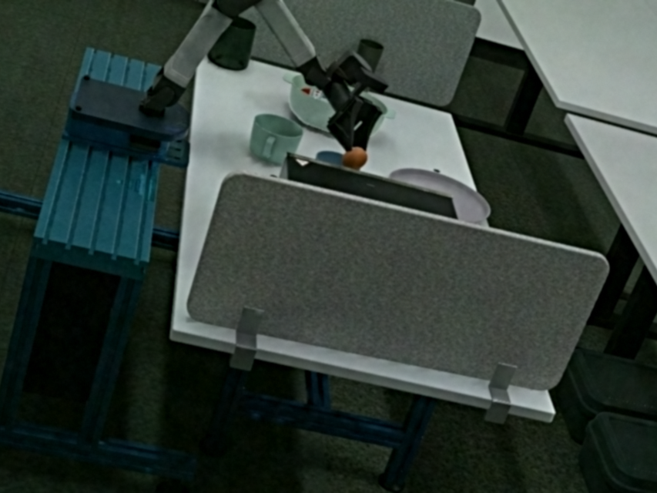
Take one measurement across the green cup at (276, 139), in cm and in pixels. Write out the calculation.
True size ≈ 12.0 cm
Edge pixels: (251, 131), (298, 147)
Size in the image = √((298 − 251)² + (147 − 131)²) = 50 px
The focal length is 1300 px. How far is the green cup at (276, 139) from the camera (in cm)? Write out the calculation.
Depth = focal length × true size ÷ size in the image = 1300 × 12.0 ÷ 50 = 312.0 cm
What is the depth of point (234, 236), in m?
2.355
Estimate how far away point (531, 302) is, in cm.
250.6
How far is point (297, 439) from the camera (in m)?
3.221
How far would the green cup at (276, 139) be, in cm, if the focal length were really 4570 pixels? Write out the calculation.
Depth = focal length × true size ÷ size in the image = 4570 × 12.0 ÷ 50 = 1096.8 cm
